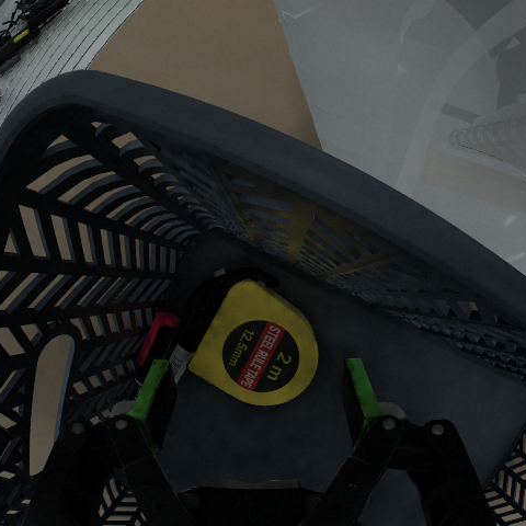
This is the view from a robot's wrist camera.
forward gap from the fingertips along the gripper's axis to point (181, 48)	0.097 metres
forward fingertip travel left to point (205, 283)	0.015 metres
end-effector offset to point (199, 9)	0.046 metres left; 0.220 metres up; 0.113 metres forward
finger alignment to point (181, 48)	0.055 metres left; 0.180 metres up
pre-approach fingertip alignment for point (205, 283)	0.025 metres left; 0.038 metres up
